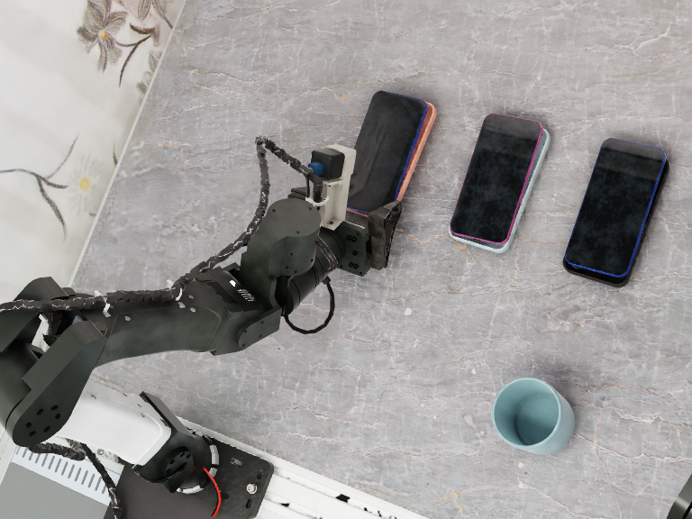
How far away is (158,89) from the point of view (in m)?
1.65

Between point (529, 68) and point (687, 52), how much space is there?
17.8 centimetres

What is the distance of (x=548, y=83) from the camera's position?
4.679 ft

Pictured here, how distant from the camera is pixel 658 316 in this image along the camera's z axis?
4.279 ft

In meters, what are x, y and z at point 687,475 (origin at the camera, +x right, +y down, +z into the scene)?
(0.343, 0.216, 1.250)

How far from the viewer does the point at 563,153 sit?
1396 millimetres

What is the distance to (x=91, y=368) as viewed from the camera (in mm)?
1114

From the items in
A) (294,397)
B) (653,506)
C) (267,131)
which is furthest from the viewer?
(267,131)

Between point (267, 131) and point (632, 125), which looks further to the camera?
point (267, 131)

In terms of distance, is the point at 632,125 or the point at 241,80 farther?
the point at 241,80

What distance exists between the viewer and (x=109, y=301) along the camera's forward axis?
113.7cm

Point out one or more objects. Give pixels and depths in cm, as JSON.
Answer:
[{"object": "black phone", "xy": [638, 170], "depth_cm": 133.5}, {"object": "blue cup", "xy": [518, 423], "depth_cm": 132.9}]

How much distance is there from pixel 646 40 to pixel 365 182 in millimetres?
355

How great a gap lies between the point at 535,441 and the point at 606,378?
9.9cm

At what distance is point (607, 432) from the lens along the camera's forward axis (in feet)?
4.24

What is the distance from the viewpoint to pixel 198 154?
1.59m

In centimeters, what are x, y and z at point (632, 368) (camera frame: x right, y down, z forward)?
(29.9, 11.4, 130.0)

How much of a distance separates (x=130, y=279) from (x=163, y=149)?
17.7 cm
